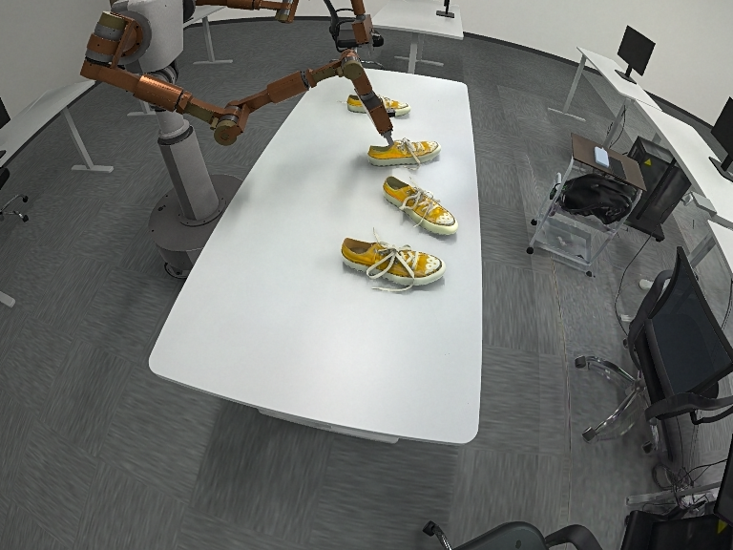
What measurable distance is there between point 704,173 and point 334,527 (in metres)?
2.619

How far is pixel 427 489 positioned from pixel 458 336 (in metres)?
0.825

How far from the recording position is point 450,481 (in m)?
1.218

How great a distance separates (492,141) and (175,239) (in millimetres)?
2397

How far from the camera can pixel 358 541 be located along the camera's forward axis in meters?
1.071

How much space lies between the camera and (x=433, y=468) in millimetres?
1252

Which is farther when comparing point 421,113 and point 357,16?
point 421,113

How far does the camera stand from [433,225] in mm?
900

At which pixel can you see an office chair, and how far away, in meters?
[691, 358], 0.820 meters

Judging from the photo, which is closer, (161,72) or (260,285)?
(260,285)

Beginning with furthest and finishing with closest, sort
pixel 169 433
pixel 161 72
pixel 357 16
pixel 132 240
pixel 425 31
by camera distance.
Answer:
pixel 425 31
pixel 132 240
pixel 169 433
pixel 357 16
pixel 161 72

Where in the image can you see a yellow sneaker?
(358, 249)

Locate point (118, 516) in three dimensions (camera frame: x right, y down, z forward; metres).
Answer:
(-1.037, 1.009, 1.003)

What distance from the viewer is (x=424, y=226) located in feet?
3.038

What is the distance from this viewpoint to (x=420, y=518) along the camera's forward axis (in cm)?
112.9

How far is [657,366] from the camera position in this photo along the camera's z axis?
0.972 m

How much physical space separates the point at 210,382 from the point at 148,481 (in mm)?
978

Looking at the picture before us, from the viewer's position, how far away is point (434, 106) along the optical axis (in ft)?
4.520

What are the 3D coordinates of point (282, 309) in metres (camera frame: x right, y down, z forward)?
(-0.185, 0.077, 0.777)
